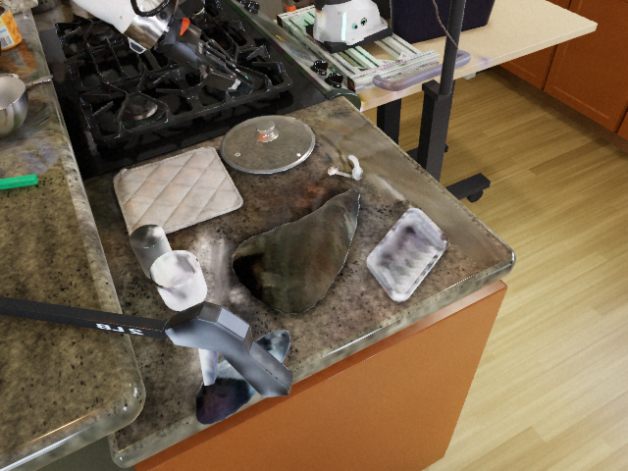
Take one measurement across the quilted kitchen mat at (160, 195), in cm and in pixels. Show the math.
Physical span ≈ 20.6 cm
Edges: (120, 209), (228, 174)
Span in pixels = √((228 − 120)² + (209 − 174)²) = 114 px
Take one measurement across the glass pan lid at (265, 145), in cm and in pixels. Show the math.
Physical span ≈ 19.2 cm
Edges: (219, 145), (313, 145)
Span in pixels = 313 − 219 = 94 px
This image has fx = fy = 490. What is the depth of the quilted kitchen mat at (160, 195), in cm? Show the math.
Depth = focal length × physical span / span in pixels = 490 × 20.6 / 114 = 88.5 cm
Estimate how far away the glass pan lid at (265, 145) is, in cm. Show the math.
Depth = focal length × physical span / span in pixels = 490 × 19.2 / 94 = 100.1 cm
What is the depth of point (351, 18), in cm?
137.2
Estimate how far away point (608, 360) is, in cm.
161.3
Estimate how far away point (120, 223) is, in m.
0.873
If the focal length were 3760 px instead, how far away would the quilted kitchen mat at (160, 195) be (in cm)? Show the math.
Depth = focal length × physical span / span in pixels = 3760 × 20.6 / 114 = 679.4 cm
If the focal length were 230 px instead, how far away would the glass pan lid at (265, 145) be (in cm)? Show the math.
Depth = focal length × physical span / span in pixels = 230 × 19.2 / 94 = 47.0 cm
